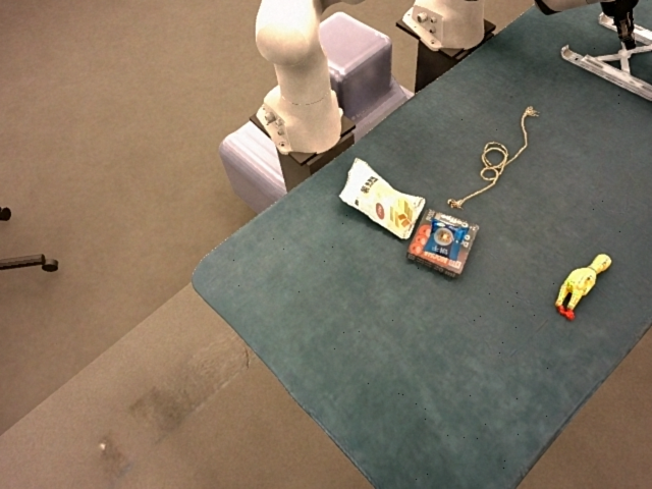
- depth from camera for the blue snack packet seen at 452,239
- about 1.039 m
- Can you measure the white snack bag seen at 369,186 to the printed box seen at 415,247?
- about 0.162 m
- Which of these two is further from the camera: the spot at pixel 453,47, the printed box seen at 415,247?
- the spot at pixel 453,47
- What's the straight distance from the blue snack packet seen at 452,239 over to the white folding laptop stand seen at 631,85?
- about 0.626 m
